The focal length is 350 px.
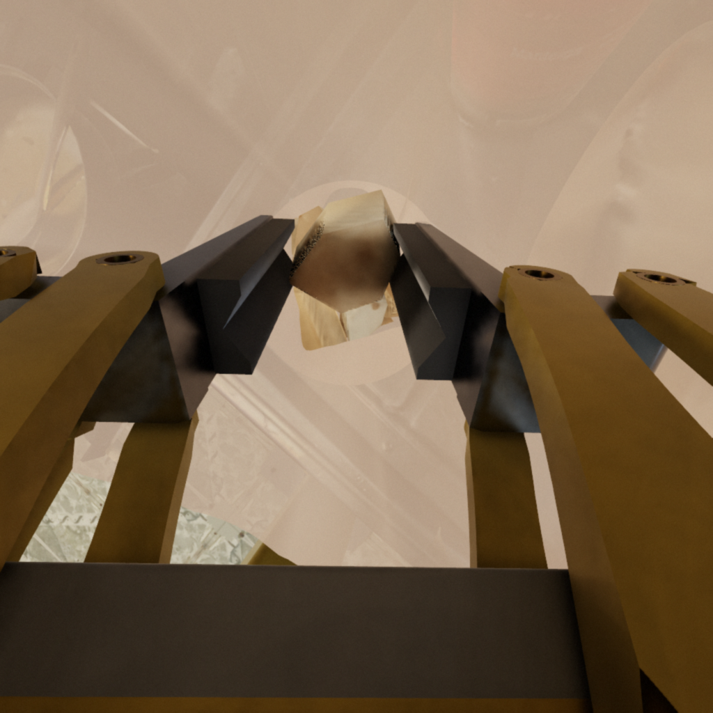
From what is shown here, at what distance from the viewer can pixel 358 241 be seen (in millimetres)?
109

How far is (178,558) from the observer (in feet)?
4.542

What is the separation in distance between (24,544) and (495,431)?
7.0 centimetres

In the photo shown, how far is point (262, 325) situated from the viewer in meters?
0.082

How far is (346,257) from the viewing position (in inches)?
4.38

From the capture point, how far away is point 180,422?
2.37 inches

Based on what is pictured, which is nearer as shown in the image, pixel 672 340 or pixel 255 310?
pixel 672 340

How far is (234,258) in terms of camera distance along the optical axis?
0.073 metres

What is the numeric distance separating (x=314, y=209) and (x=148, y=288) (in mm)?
145

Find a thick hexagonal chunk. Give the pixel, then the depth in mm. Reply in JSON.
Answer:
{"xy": [343, 272], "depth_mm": 114}

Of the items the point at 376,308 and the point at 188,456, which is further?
the point at 376,308

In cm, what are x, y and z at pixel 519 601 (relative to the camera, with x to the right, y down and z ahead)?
(0.8, 1.2, 1.7)

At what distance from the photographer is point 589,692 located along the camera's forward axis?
0.047 ft

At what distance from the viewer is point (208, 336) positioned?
67 mm

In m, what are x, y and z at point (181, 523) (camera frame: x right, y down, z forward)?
(-0.694, 0.664, 1.370)
